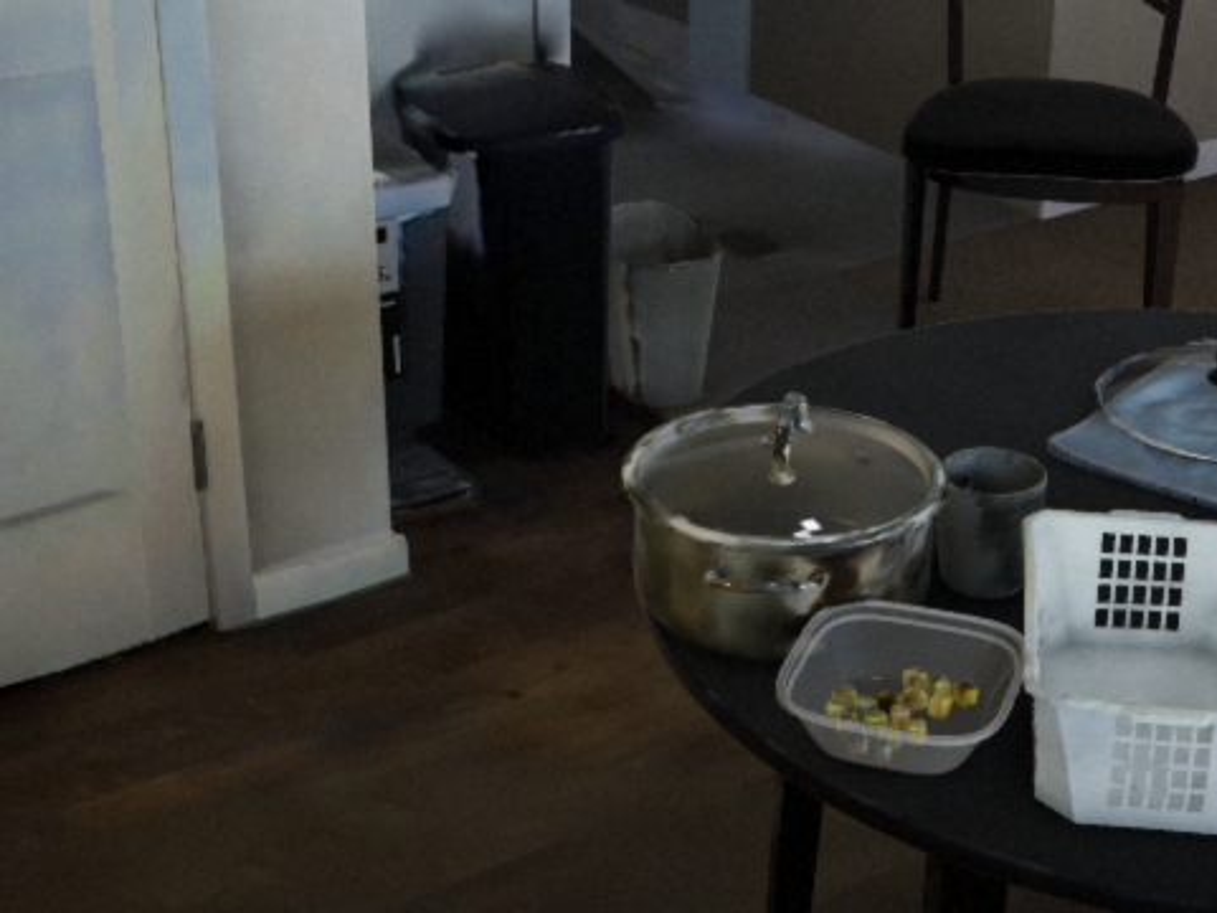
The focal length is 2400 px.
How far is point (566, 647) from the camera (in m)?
3.36
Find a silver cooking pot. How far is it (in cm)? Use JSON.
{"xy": [688, 602], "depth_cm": 186.4}
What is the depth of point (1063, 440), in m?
2.22
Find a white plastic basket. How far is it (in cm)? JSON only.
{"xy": [1139, 691], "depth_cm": 183.9}
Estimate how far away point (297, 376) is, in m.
3.32
